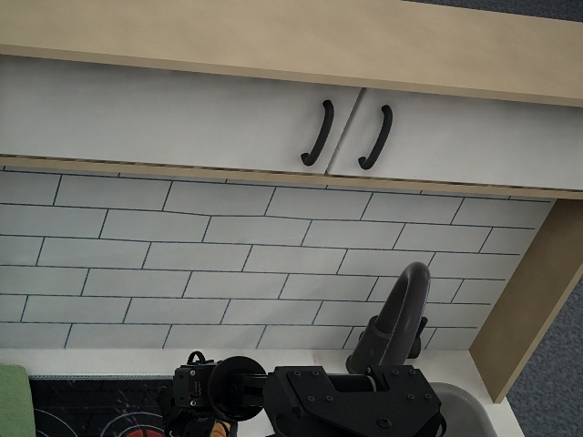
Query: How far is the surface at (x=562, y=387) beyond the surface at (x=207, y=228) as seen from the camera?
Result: Approx. 124 centimeters
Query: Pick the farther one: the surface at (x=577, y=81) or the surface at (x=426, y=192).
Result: The surface at (x=426, y=192)
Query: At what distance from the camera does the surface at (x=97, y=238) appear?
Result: Approx. 123 centimeters
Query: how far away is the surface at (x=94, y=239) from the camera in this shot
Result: Approx. 123 centimeters
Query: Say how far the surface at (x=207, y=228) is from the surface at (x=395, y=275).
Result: Approx. 22 centimeters
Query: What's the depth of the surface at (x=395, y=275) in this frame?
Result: Approx. 138 centimeters
